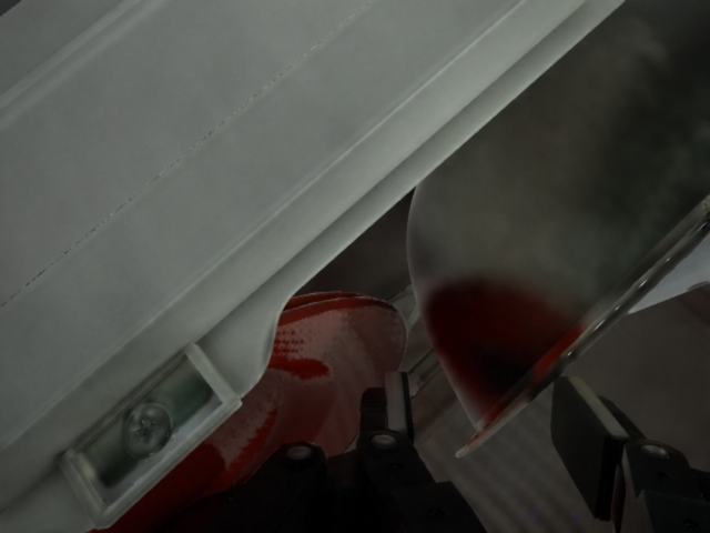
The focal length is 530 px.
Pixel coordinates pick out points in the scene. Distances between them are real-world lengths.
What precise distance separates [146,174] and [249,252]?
1.8 cm

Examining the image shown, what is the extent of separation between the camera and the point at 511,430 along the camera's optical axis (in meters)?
0.32

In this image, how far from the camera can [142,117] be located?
73 millimetres

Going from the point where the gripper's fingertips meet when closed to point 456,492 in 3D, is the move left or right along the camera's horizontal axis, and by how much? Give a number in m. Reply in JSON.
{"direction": "left", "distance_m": 0.019}

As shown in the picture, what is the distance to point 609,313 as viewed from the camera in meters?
0.10

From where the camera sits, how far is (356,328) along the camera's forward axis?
0.18 metres

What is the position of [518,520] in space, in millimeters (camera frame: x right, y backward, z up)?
(94, -308, -146)

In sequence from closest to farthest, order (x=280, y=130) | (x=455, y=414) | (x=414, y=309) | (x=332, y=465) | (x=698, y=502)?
(x=280, y=130) → (x=698, y=502) → (x=332, y=465) → (x=414, y=309) → (x=455, y=414)

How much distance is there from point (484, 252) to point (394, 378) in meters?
0.04

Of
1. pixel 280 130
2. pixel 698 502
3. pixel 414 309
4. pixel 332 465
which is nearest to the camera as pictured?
pixel 280 130

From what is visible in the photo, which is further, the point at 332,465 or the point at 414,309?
the point at 414,309

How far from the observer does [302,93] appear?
0.230ft

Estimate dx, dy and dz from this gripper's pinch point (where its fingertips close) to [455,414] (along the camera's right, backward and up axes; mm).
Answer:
(25, -167, -50)

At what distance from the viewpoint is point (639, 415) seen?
1.035 feet

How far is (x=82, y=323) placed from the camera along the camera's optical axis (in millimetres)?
64

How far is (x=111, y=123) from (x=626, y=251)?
3.84 inches

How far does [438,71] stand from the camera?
6.8cm

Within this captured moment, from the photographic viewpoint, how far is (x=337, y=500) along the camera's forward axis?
4.33 inches

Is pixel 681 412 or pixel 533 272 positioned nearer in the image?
pixel 533 272

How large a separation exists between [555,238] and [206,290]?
0.08m

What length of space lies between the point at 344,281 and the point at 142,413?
0.14 meters

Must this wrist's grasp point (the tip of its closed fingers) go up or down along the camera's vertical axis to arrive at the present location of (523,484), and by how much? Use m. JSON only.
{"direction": "down", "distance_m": 0.085}

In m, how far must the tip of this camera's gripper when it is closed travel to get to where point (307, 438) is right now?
0.12

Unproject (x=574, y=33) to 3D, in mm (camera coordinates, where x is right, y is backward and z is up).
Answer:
(33, -81, 35)

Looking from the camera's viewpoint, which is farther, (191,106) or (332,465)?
(332,465)

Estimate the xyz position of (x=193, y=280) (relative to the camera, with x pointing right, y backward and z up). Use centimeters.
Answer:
(-1.9, -6.4, -0.2)

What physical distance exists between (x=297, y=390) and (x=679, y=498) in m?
0.16
